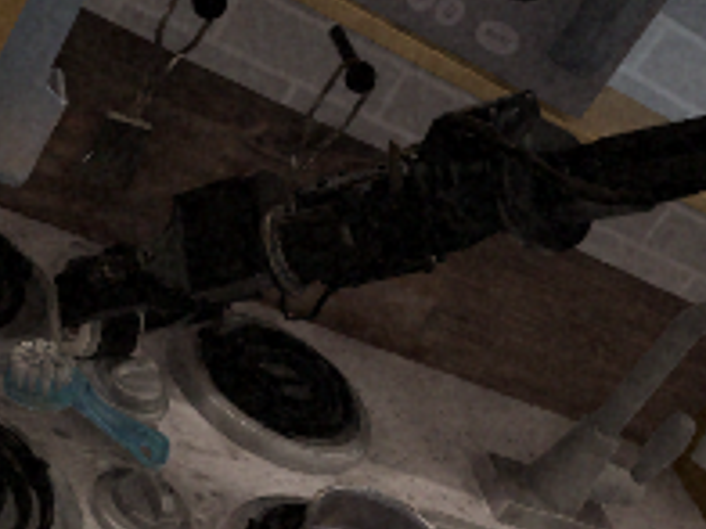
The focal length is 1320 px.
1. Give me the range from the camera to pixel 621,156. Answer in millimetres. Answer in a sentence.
Its depth is about 463 mm.
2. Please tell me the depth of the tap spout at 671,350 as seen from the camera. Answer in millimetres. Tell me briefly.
789 mm.
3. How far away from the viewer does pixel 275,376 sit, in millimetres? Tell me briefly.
About 781 mm.
